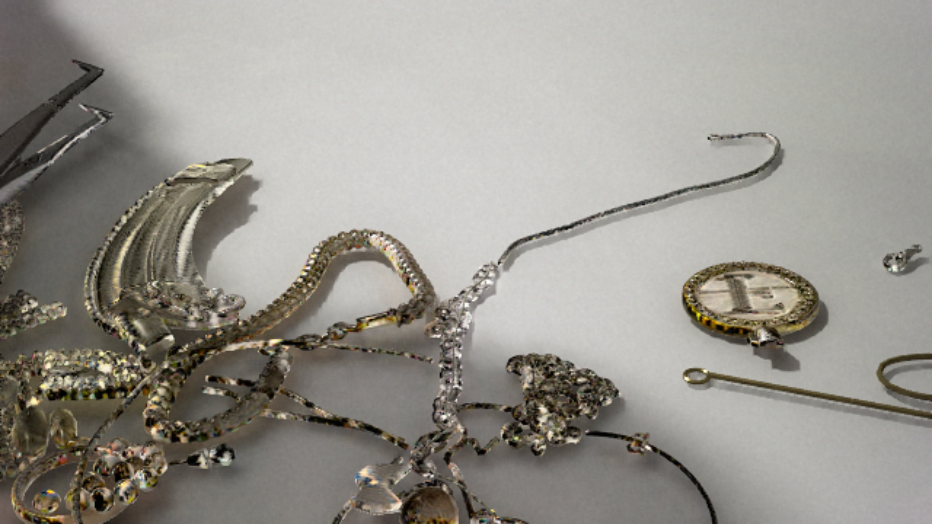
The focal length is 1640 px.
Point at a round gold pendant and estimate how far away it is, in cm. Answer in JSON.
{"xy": [771, 313], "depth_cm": 30.2}
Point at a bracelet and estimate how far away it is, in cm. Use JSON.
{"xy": [268, 318], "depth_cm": 30.9}
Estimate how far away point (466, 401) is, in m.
0.287
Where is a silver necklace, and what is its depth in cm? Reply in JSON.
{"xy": [434, 435], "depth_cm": 27.2}
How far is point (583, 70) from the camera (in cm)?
41.7
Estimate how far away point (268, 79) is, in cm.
42.3
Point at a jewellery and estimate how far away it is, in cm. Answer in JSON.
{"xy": [552, 387], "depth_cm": 28.2}
